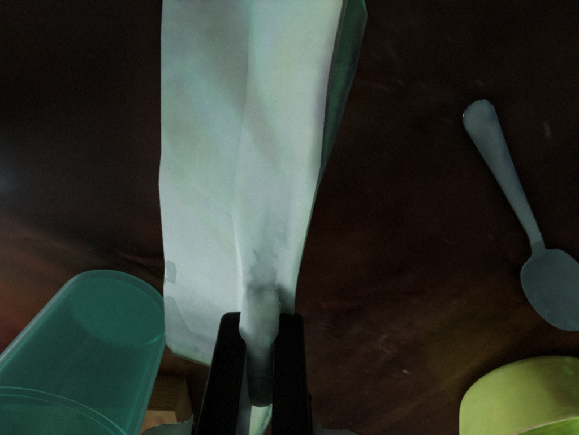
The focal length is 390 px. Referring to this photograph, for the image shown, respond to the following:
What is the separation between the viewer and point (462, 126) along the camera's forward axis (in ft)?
0.54

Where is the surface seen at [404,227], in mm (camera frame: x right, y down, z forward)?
(57, 5, 193)

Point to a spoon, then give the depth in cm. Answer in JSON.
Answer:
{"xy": [547, 295], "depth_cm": 20.3}

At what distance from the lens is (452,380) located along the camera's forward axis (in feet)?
0.84

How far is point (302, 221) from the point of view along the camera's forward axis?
8.0 centimetres

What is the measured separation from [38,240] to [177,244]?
11.5 centimetres

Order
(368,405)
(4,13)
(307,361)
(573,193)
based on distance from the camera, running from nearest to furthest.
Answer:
(4,13), (573,193), (307,361), (368,405)

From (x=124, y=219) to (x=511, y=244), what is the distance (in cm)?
19.7

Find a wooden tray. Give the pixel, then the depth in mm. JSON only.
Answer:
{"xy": [182, 416], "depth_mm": 262}

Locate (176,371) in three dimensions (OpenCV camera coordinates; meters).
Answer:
(-0.076, 0.103, 0.261)

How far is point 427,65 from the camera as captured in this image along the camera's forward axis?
153mm

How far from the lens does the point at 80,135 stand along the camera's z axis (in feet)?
0.57

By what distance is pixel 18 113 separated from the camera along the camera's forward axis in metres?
0.17

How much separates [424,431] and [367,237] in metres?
0.19

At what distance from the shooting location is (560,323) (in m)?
0.20

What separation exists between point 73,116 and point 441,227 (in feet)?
0.58

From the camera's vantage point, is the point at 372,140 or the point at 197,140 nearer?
the point at 197,140

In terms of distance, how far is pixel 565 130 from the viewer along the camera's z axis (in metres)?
0.17

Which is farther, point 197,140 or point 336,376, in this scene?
point 336,376
